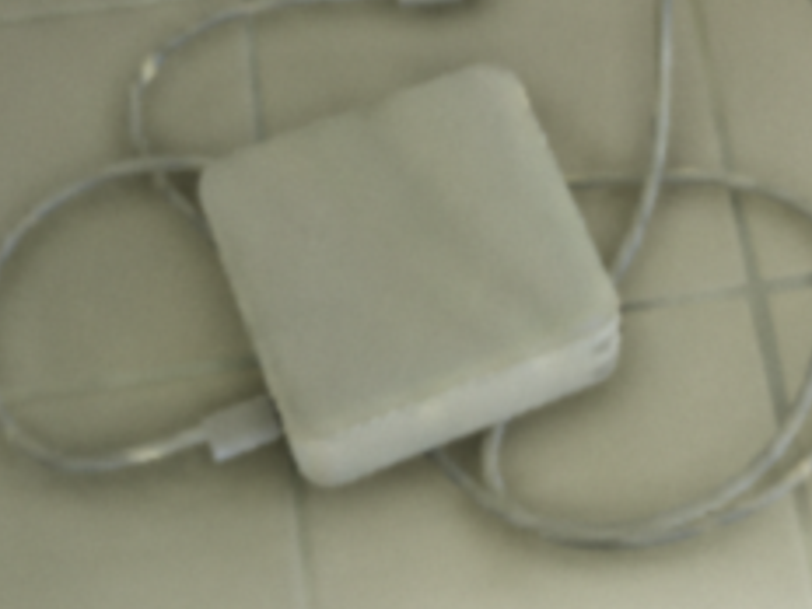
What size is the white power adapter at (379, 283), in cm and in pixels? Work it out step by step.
Actual span ≈ 7.7 cm
Opposite edges: (249, 332), (577, 210)
Span in the image = √((577 - 249)² + (332 - 210)²) = 350 px
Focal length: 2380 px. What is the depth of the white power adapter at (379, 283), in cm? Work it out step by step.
Depth = focal length · actual span / span in the image = 2380 · 7.7 / 350 = 52.4 cm
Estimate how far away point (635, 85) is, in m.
0.589
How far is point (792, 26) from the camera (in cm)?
59.8
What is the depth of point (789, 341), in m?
0.555
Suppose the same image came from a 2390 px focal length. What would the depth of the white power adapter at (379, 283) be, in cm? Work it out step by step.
Depth = focal length · actual span / span in the image = 2390 · 7.7 / 350 = 52.6 cm
